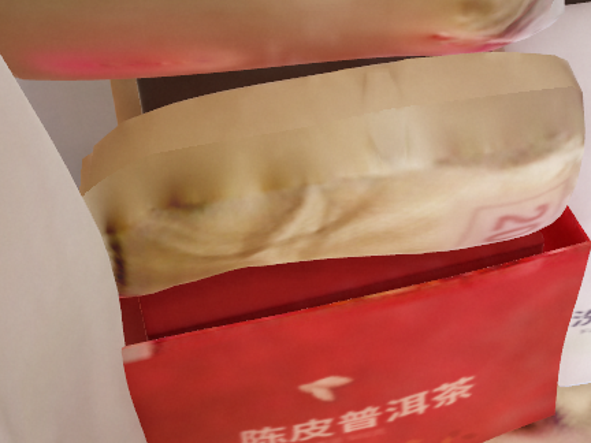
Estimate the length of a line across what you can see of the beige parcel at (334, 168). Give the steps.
Real size ~ 9.2 cm
Edges: (321, 73), (347, 256)
Size in the image = sqrt((347 - 321)**2 + (256 - 73)**2) = 185 px
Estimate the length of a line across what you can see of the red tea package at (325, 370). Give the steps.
Real size ~ 23.3 cm
Edges: (135, 410), (570, 320)
Size in the image = sqrt((570 - 135)**2 + (410 - 320)**2) = 444 px
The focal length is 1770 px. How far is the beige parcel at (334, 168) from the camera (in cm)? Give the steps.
Depth = focal length * real size / size in the image = 1770 * 9.2 / 185 = 88.0 cm
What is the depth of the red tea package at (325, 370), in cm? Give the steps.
Depth = focal length * real size / size in the image = 1770 * 23.3 / 444 = 92.9 cm
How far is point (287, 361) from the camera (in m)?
0.893
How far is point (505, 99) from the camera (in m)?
0.821
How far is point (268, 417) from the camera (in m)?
0.933
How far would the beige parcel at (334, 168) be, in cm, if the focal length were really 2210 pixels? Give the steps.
Depth = focal length * real size / size in the image = 2210 * 9.2 / 185 = 109.9 cm
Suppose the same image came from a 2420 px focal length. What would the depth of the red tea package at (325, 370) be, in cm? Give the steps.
Depth = focal length * real size / size in the image = 2420 * 23.3 / 444 = 127.0 cm
